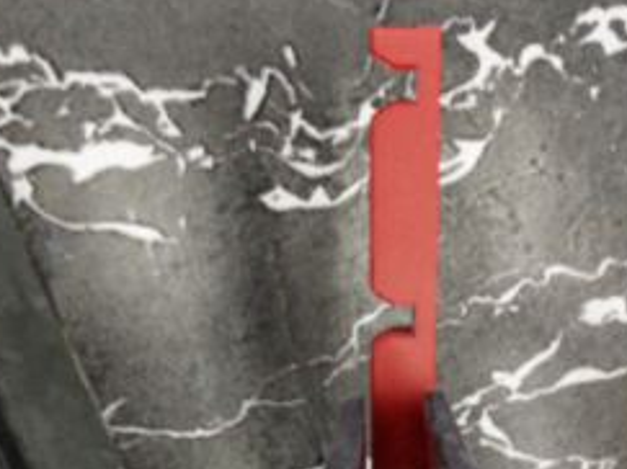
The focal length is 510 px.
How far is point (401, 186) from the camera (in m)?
0.110
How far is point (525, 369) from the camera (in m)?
0.200
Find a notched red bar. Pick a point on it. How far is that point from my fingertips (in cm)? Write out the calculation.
Where the fingertips would meet: pixel (400, 447), depth: about 12.6 cm
Notched red bar: pixel (403, 153), depth: about 10.9 cm
Forward = object depth - fingertip depth = 10.9 - 12.6 = -1.7 cm
Right of the fingertips: about 0.0 cm
Down from the fingertips: about -7.1 cm
Total distance = sqrt(forward^2 + right^2 + down^2) = sqrt((-1.7)^2 + 0.0^2 + (-7.1)^2) = 7.3 cm
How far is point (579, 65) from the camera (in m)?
0.182
